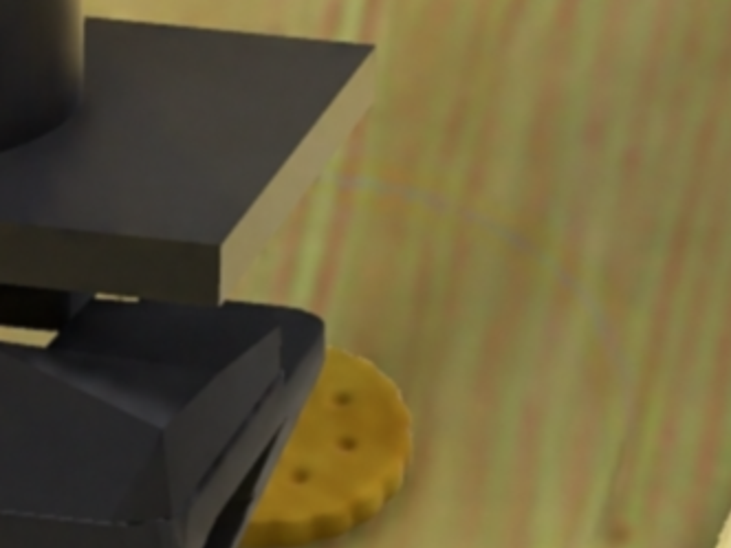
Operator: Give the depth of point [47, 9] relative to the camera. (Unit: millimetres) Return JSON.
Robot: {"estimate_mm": 499}
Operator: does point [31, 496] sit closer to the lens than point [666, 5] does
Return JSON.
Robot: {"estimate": true}
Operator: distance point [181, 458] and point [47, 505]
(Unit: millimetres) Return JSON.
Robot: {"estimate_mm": 13}
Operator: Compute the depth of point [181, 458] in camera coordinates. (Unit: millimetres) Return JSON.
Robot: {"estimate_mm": 489}
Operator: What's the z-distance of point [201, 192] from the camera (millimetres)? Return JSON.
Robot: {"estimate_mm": 488}
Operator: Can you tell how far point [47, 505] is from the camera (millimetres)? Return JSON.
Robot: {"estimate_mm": 486}
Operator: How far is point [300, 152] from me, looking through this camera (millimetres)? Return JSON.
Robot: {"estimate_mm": 504}
